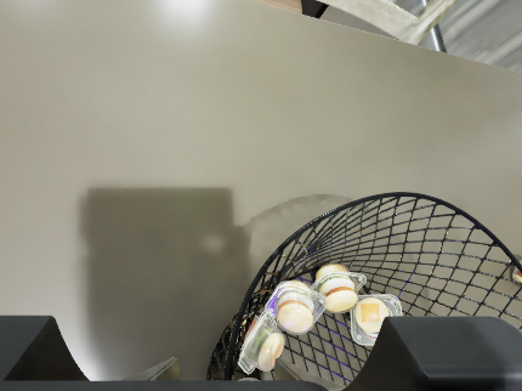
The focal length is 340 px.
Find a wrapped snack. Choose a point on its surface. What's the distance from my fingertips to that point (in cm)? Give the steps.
Where the fingertips would meet: pixel (227, 365), depth ≈ 14.8 cm
Wrapped snack: pixel (294, 299), depth ≈ 22.2 cm
Ahead = object depth - fingertip depth = 22.2 - 14.8 = 7.4 cm
Right of the fingertips ≈ 4.2 cm
Down from the fingertips ≈ -0.1 cm
Total distance = √(ahead² + right² + down²) = √(7.4² + 4.2² + (-0.1)²) = 8.5 cm
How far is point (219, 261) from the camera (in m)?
0.248
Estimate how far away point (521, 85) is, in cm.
47.1
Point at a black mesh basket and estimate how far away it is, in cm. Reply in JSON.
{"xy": [248, 300], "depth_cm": 14.1}
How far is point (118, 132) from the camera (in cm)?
25.9
